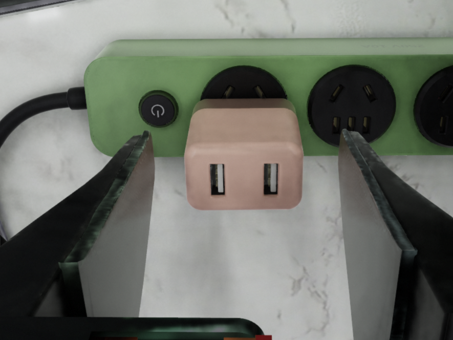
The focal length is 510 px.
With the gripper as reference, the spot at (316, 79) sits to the right.
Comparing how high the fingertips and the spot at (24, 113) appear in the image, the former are lower.
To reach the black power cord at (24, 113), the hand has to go left.
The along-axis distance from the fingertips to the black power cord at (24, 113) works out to 0.063 metres.
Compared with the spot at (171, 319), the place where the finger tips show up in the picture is higher.
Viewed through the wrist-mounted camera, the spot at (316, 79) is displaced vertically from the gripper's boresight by 0.016 metres up.
